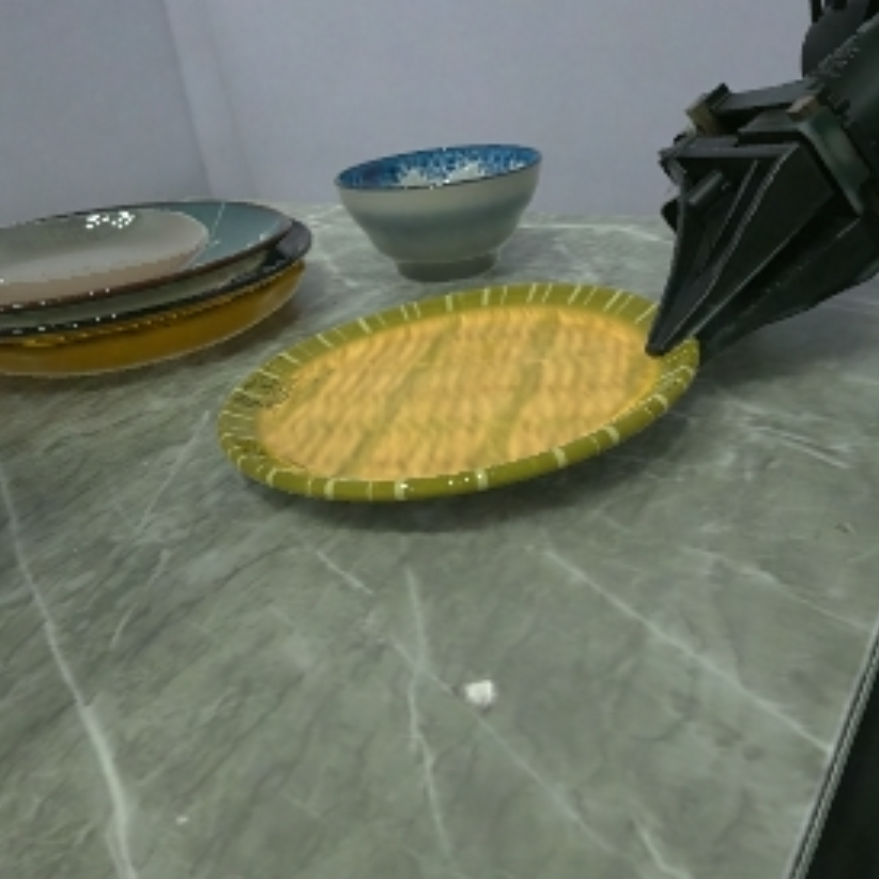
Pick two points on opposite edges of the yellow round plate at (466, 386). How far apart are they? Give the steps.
Real size ~ 17.2 cm
Opposite edges: (218, 441), (698, 345)
Size in pixels = sqrt((698 - 218)**2 + (441 - 345)**2) = 490 px
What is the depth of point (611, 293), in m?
0.35
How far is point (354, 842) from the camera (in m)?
0.16
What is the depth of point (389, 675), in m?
0.20
